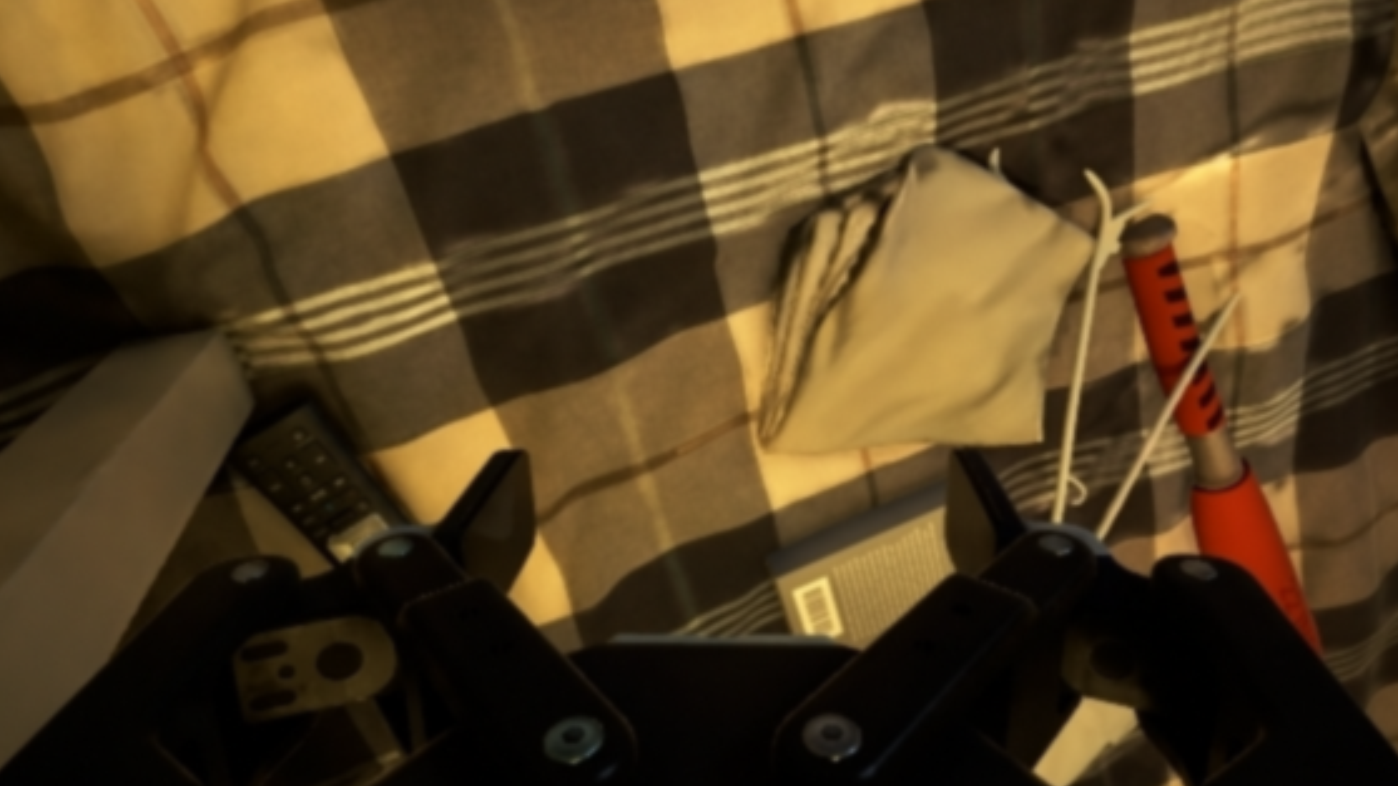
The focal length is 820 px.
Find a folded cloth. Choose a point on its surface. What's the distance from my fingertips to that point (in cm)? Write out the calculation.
Where the fingertips would meet: pixel (741, 463), depth ≈ 18.3 cm
Folded cloth: pixel (939, 335), depth ≈ 54.5 cm
Ahead = object depth - fingertip depth = 54.5 - 18.3 = 36.2 cm
Right of the fingertips ≈ 11.9 cm
Down from the fingertips ≈ -1.9 cm
Total distance = √(ahead² + right² + down²) = √(36.2² + 11.9² + (-1.9)²) = 38.2 cm
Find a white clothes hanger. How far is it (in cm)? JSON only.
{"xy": [1115, 224], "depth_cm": 58.4}
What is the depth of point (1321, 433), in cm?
71.0
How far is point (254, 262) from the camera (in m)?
0.43
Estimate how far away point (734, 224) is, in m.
0.50
